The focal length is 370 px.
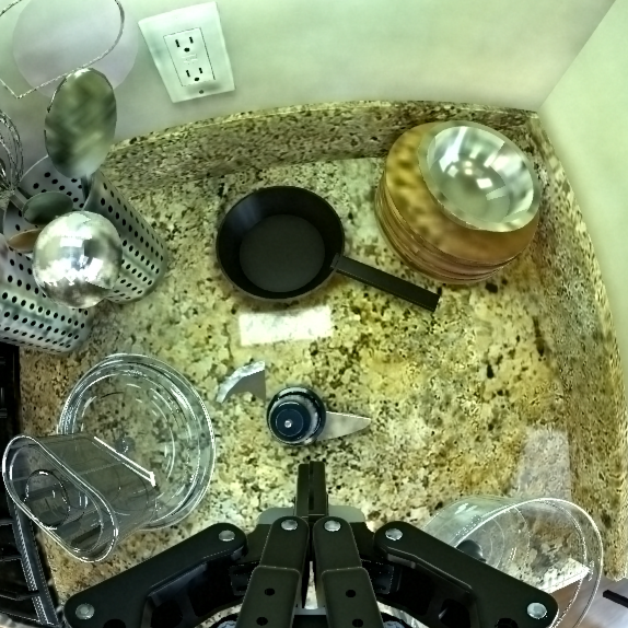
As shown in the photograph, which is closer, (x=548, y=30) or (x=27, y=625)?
(x=548, y=30)

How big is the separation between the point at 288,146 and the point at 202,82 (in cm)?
14.5

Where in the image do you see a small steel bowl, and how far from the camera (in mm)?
(471,171), 383 mm

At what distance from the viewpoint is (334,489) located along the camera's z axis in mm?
385

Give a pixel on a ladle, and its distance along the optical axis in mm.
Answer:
(72, 253), 207 mm

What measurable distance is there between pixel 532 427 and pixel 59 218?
533 millimetres

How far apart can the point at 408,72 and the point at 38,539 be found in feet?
2.469

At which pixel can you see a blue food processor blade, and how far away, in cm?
(302, 407), 28.6 cm

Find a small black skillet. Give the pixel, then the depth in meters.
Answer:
[277, 245], 0.447 meters

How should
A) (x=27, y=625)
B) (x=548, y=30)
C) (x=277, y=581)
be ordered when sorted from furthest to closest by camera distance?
(x=27, y=625)
(x=548, y=30)
(x=277, y=581)

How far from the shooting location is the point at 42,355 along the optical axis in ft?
1.372

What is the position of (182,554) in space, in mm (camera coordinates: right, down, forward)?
(-37, 66, 84)

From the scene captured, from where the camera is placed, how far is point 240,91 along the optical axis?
347 mm

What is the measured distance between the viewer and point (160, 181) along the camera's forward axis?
456 mm

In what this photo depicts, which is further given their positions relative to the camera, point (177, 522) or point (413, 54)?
point (177, 522)

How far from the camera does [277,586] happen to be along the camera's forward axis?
0.071 metres

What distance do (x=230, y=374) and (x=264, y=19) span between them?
37.1 centimetres

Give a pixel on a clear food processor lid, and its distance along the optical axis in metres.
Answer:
(155, 426), 0.363 metres

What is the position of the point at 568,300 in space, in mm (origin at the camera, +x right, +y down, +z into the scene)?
(313, -24, 389)

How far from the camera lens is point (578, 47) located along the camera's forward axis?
0.272m

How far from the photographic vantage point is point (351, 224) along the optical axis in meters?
0.460

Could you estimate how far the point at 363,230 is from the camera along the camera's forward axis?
0.458 m

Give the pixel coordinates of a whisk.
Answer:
(21, 198)
